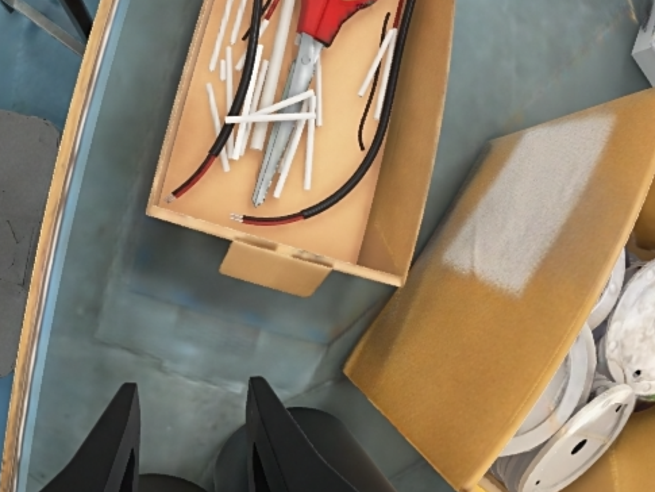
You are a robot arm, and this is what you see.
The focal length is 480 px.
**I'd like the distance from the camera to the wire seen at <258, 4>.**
25.4 cm

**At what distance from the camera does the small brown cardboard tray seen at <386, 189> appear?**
27.5 cm

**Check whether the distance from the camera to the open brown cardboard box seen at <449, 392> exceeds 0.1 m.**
yes

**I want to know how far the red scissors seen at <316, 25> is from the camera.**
25.7 cm

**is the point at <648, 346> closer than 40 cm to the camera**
yes

